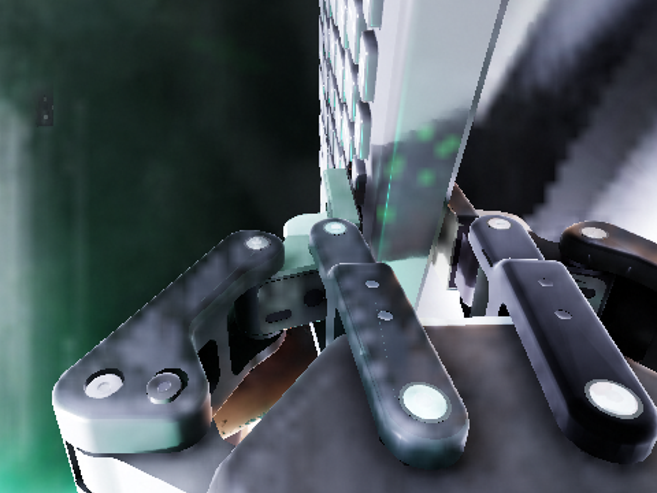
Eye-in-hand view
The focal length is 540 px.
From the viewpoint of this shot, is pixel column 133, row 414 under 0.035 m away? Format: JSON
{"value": false}
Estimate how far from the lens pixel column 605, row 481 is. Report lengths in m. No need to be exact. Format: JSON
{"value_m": 0.07}
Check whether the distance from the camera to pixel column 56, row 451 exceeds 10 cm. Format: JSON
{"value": true}
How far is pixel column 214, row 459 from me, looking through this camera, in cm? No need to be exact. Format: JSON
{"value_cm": 8}
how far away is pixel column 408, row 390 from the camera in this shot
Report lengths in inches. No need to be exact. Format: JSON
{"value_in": 3}
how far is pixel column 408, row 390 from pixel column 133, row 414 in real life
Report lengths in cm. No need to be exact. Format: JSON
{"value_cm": 4}
